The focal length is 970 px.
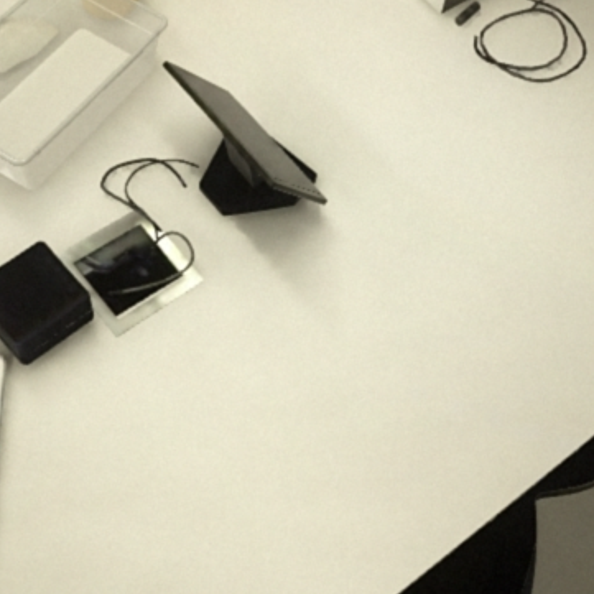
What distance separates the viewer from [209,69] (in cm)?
161.0

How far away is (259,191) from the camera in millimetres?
1479

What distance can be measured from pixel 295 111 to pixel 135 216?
0.32 m

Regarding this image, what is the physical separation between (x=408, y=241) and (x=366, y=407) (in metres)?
0.28

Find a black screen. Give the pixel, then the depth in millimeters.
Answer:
(241, 158), 1431 millimeters

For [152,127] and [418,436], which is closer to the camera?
[418,436]

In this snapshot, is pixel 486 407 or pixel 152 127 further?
pixel 152 127

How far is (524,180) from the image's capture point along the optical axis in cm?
154.5

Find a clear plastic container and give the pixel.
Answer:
(43,81)

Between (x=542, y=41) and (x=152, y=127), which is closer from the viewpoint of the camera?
(x=152, y=127)

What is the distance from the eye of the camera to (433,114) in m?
1.60

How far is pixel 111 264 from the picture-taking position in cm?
143.2

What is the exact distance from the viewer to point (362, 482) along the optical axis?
4.262 ft

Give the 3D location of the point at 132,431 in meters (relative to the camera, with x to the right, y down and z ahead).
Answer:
(-0.215, 0.178, 1.318)

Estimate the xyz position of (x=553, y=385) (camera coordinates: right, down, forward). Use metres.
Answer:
(0.374, 0.129, 1.378)

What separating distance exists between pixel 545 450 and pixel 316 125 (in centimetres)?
63.2

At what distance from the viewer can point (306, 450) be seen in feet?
4.32

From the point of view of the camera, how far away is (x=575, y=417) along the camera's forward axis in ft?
4.45

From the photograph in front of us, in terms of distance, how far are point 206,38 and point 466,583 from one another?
0.98 metres
